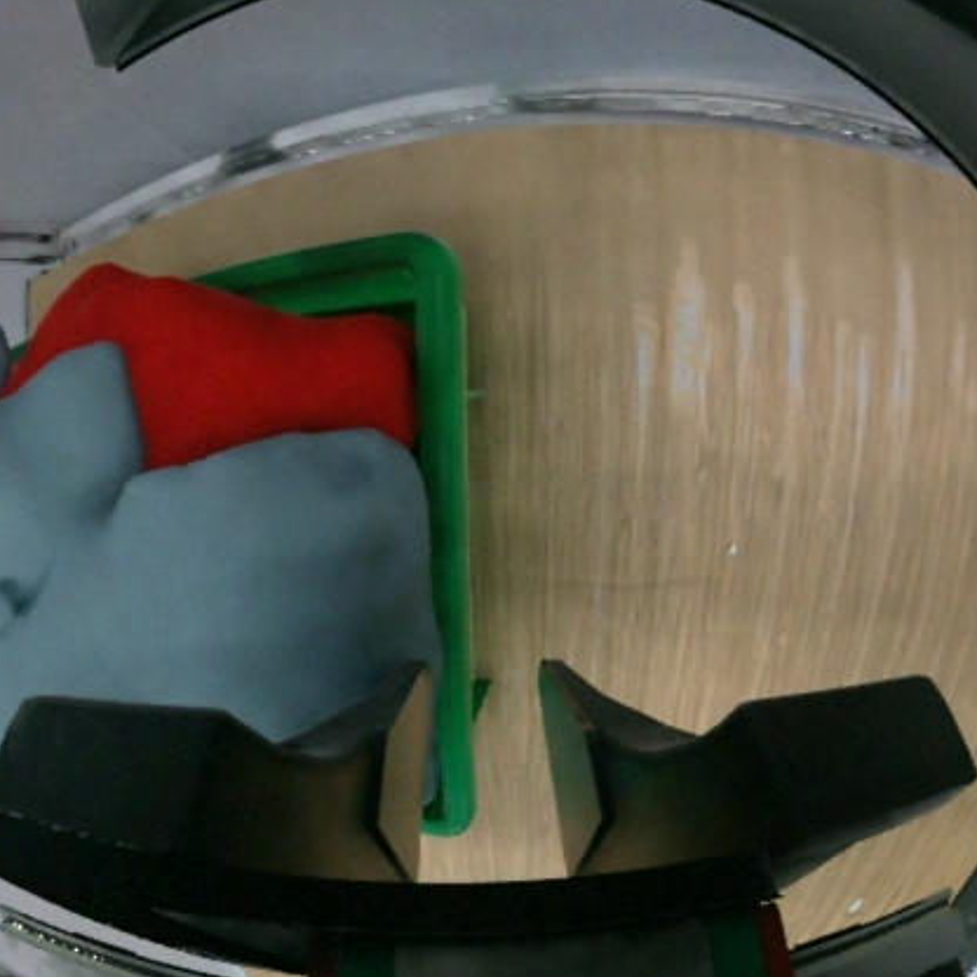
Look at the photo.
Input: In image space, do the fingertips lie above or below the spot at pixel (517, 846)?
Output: In the photo, the fingertips are above the spot at pixel (517, 846).
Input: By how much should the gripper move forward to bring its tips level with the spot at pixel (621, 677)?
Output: Close to 5.1 cm.
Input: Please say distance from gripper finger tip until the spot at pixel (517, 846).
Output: I'd put it at 21.7 cm.
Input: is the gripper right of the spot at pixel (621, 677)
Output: no
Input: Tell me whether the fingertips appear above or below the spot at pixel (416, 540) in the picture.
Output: In the picture, the fingertips are below the spot at pixel (416, 540).
